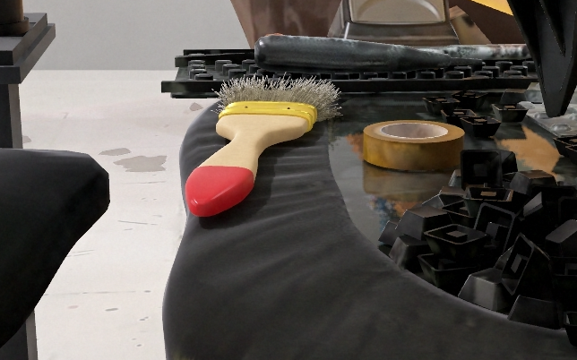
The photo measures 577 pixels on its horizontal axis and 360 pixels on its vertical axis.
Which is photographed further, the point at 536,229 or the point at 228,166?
the point at 228,166

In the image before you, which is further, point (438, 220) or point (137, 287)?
point (137, 287)

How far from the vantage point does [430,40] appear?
2.074 meters

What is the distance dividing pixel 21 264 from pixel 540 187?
0.286 metres

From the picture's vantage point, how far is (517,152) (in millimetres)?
592

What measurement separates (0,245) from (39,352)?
913 mm

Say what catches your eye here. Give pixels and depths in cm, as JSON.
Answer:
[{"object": "grey screwdriver", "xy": [369, 54], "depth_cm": 75.0}, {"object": "loose black keycap", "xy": [466, 98], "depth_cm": 69.1}, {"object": "wooden paintbrush", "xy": [251, 115], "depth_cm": 62.4}]

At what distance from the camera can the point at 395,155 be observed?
55.3 centimetres

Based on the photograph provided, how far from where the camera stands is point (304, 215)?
1.587 feet

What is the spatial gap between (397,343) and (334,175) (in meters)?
0.203

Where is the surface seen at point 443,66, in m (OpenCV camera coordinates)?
(0.105, -0.076, 0.761)

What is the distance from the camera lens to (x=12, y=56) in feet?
2.598

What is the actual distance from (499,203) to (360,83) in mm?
306

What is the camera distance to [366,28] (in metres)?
2.064

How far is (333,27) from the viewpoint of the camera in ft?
7.026

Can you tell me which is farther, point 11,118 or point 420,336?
point 11,118

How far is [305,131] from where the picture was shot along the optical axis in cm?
61.4

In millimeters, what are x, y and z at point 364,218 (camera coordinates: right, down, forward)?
(32, 17, 481)
